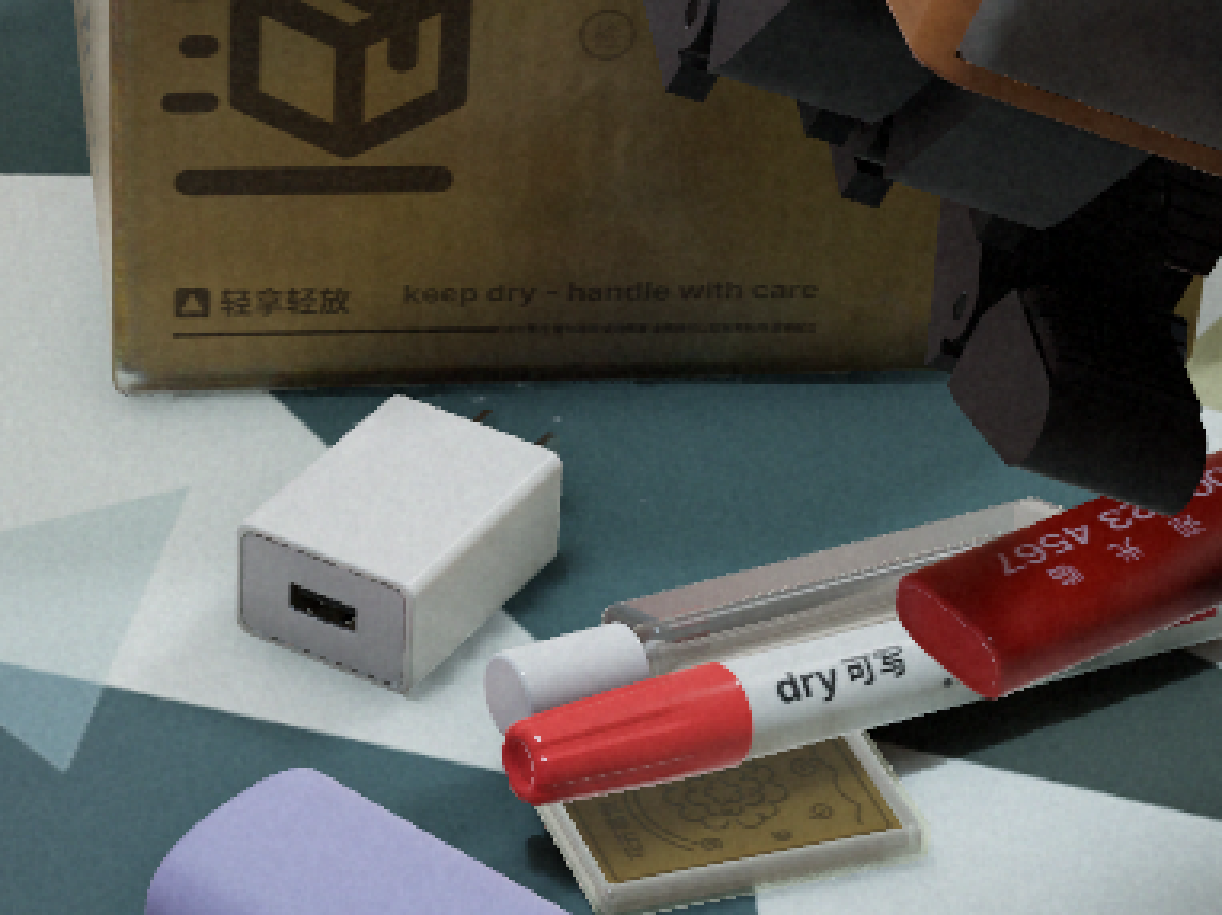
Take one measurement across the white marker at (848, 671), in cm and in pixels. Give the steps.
Physical span ≈ 1.6 cm
Edge pixels: (838, 633), (863, 728)
Span in pixels = √((863 − 838)² + (728 − 633)²) = 98 px
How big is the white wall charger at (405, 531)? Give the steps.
Physical span ≈ 5.4 cm
Edge pixels: (281, 646), (512, 435)
Span in pixels = √((512 − 281)² + (646 − 435)²) = 313 px
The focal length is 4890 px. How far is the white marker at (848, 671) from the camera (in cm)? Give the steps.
Distance from the camera = focal length × physical span / span in pixels = 4890 × 1.6 / 98 = 79.8 cm
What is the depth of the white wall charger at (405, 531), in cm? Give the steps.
Distance from the camera = focal length × physical span / span in pixels = 4890 × 5.4 / 313 = 84.4 cm
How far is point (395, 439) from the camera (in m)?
0.82
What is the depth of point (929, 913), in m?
0.76
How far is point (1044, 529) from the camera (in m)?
0.67
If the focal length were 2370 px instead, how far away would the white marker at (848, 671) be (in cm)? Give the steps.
Distance from the camera = focal length × physical span / span in pixels = 2370 × 1.6 / 98 = 38.7 cm
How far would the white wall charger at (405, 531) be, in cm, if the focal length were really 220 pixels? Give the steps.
Distance from the camera = focal length × physical span / span in pixels = 220 × 5.4 / 313 = 3.8 cm
